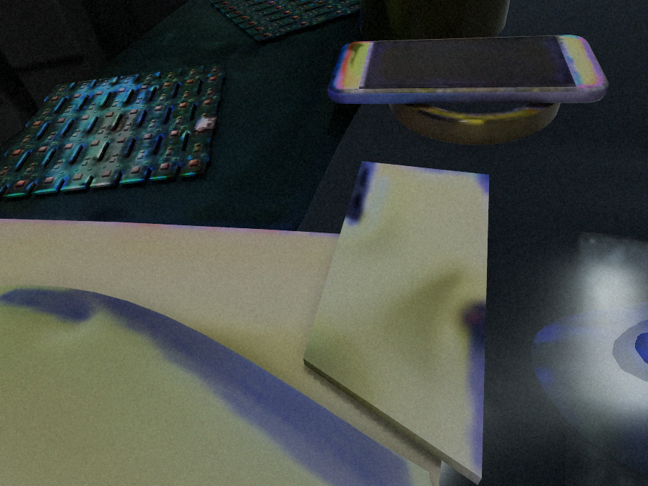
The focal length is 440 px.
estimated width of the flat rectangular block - 5.9 centimeters
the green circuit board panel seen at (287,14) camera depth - 38.7 centimeters
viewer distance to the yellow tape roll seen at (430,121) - 23.3 centimeters
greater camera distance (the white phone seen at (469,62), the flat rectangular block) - the white phone
